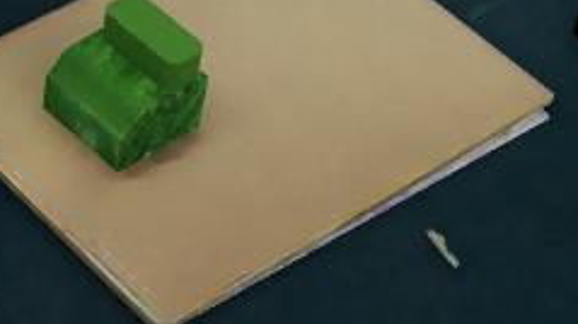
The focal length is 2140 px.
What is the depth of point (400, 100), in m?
1.192
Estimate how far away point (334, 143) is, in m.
1.167
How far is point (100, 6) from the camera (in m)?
1.223
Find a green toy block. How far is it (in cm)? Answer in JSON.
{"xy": [131, 97], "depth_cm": 112.3}
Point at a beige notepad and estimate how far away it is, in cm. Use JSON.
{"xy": [337, 124], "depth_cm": 117.6}
